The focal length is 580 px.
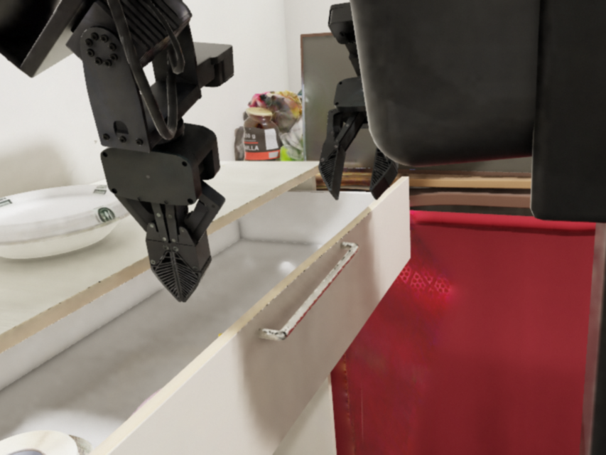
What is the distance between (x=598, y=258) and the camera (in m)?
0.466

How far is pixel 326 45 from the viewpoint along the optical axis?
1.232 meters

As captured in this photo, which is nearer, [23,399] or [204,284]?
[23,399]

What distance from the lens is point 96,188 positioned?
760mm

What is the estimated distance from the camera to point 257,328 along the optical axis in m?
0.513

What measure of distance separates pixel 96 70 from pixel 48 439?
263 millimetres

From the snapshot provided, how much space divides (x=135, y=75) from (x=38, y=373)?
465 millimetres

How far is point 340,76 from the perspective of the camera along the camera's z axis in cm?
123.2

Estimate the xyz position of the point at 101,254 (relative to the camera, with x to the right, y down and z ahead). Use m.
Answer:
(-0.222, 0.029, 0.638)

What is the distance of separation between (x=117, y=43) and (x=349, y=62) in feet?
2.945

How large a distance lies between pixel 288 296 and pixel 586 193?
29.4 cm

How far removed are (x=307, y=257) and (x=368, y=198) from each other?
0.146 m

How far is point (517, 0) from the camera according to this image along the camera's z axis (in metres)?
0.360

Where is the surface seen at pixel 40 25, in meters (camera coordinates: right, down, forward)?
(-0.195, -0.150, 0.430)

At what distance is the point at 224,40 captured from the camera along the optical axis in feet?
4.589

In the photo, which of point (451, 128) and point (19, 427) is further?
point (19, 427)

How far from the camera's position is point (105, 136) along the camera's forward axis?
0.423m

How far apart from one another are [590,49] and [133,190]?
34.9cm

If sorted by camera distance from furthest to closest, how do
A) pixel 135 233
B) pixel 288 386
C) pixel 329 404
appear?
1. pixel 329 404
2. pixel 135 233
3. pixel 288 386

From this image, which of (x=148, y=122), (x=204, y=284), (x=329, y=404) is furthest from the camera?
(x=329, y=404)

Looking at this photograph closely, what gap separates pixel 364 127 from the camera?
0.809m

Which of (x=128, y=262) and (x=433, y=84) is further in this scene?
(x=128, y=262)

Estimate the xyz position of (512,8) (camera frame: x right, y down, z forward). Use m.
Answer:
(0.132, -0.138, 0.363)
